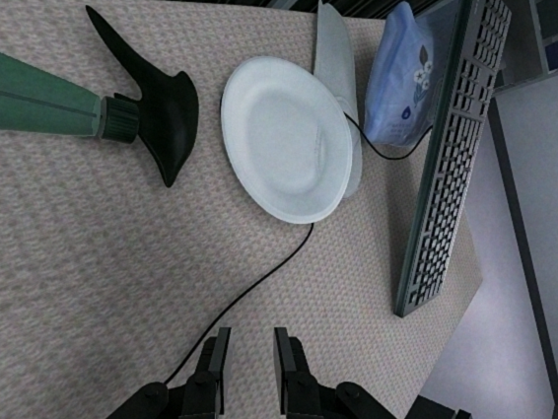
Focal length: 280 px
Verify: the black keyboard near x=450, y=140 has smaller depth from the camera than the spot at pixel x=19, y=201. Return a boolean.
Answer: False
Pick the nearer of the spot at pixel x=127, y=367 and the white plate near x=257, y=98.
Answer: spot at pixel x=127, y=367
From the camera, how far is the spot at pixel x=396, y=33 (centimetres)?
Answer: 36.9
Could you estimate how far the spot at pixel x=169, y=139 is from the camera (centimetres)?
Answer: 22.4
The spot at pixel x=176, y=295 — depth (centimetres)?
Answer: 23.3
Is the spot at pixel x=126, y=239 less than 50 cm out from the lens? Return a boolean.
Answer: True
